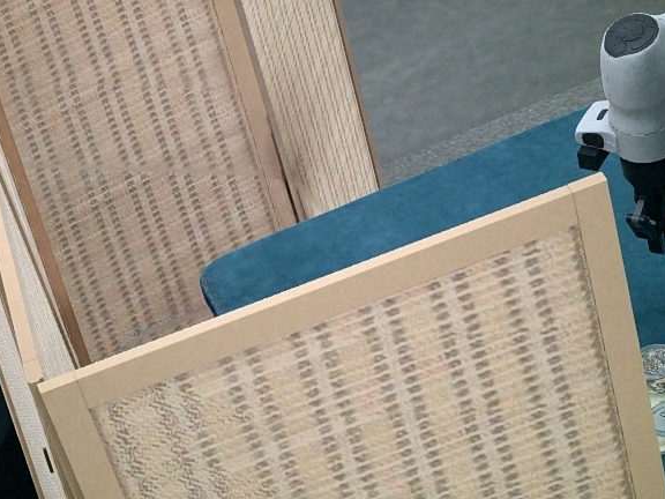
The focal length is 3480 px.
How far does the clear round lid located at (659,421) sit from the round container located at (662,382) (centimeters)? Format: JSON
=> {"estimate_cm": 5}
From the camera, how far is the round container located at (662,382) (centimeters)? Format: JSON
=> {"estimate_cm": 439}
I'd like to know the distance between the spot at (479,186) and the spot at (367,176). Use centimeters. Format: JSON
=> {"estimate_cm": 73}
What depth does the camera see the clear round lid located at (659,421) at (centimeters)? Format: JSON
=> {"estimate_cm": 436}
For this image, determine the depth of the spot at (109,467). Use centimeters. Format: JSON
=> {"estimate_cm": 317}
Which is closer: the spot at (367,176), the spot at (256,358)? Format: JSON
=> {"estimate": "spot at (256,358)"}
How far from the camera would you say the spot at (378,181) is (centimeters)? Format: JSON
=> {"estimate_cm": 562}
For this photo, is the spot at (479,186) or the spot at (294,370) closer to the camera? Format: JSON
=> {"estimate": "spot at (294,370)"}
